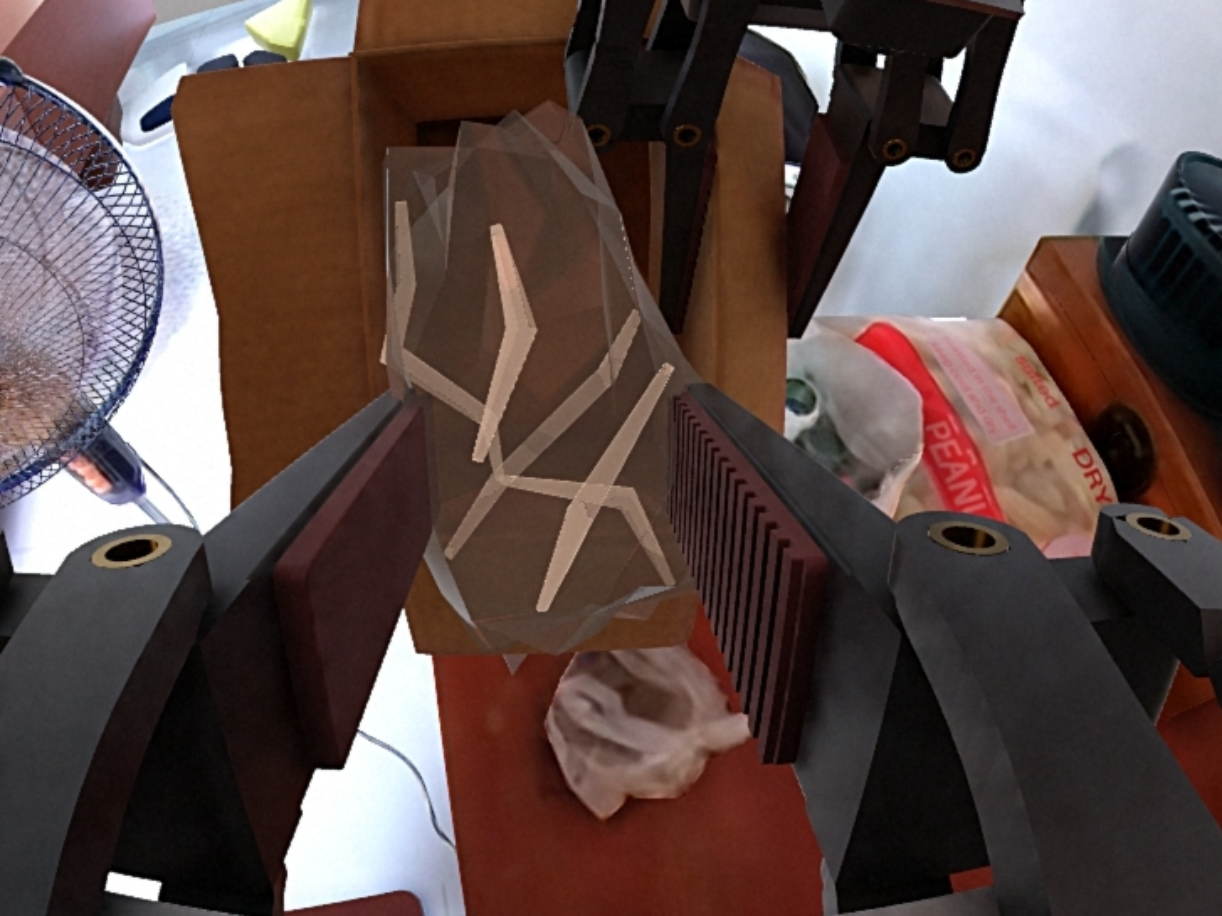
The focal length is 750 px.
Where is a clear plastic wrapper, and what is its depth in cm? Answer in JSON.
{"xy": [585, 340], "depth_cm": 10.7}
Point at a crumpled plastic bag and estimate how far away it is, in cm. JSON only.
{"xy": [663, 737], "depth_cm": 27.2}
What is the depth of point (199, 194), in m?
0.161
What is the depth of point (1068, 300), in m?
0.347
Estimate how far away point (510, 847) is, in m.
0.300
